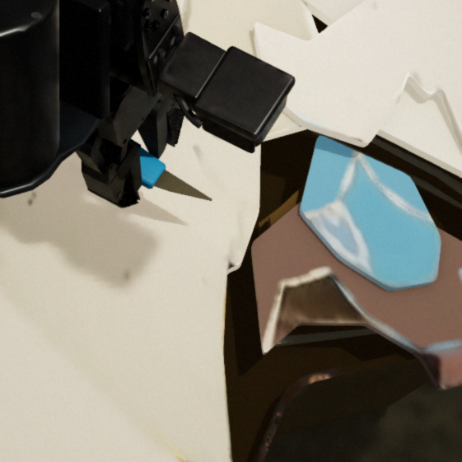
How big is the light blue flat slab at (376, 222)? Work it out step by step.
Physical size ≈ 13.1 cm
Edge pixels: (303, 189), (440, 252)
Apparent size = √((440 - 303)² + (252 - 189)²) = 151 px
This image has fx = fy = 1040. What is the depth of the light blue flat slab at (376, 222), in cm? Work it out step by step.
Depth = focal length × physical size / apparent size = 1040 × 13.1 / 151 = 90.2 cm
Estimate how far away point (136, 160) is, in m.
0.79
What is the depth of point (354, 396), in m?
1.11
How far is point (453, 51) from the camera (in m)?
0.94
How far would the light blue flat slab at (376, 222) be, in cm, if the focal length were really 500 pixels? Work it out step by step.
Depth = focal length × physical size / apparent size = 500 × 13.1 / 151 = 43.4 cm
